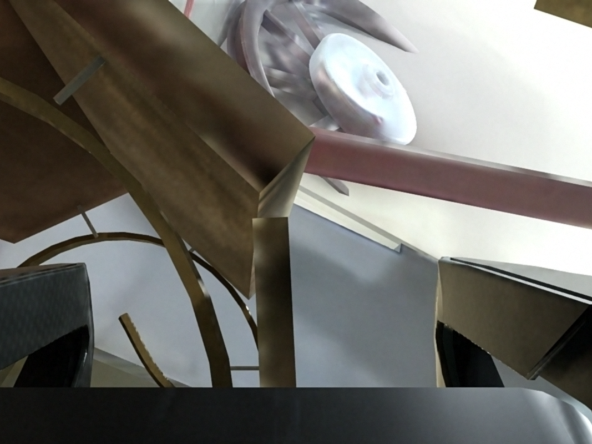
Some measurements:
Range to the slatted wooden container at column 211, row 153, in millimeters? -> Approximately 111 millimeters.
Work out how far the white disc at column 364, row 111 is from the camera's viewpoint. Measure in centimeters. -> The depth is 95.0 centimeters.
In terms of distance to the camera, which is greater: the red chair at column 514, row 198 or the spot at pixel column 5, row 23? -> Probably the red chair at column 514, row 198.
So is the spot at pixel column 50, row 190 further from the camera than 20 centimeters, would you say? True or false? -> true
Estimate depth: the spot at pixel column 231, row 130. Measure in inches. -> Maybe 4.3 inches.
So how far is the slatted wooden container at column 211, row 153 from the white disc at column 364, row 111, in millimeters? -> 852 millimeters or so.
